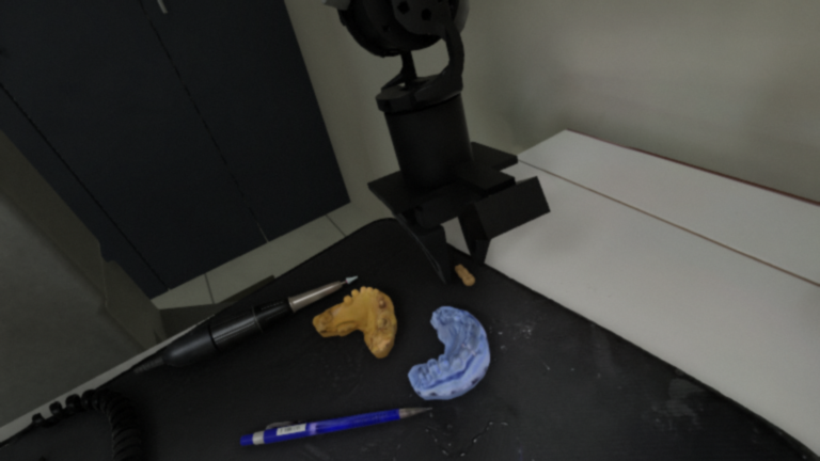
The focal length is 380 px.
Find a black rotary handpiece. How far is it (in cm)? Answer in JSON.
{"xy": [201, 344], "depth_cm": 31.5}
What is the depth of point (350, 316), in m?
0.326
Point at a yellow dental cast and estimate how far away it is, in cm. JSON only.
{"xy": [381, 326], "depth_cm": 30.2}
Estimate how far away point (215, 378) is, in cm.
31.4
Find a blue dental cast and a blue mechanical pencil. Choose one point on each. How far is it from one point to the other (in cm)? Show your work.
Blue dental cast: at (440, 374), depth: about 25.7 cm
Blue mechanical pencil: at (309, 431), depth: about 25.7 cm
Gap in the image plane: about 9.6 cm
Depth gap = 25.7 - 25.7 = 0.0 cm
Total distance = sqrt(gap in the image plane^2 + depth gap^2) = sqrt(9.6^2 + 0.0^2) = 9.6 cm
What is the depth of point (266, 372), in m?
0.309
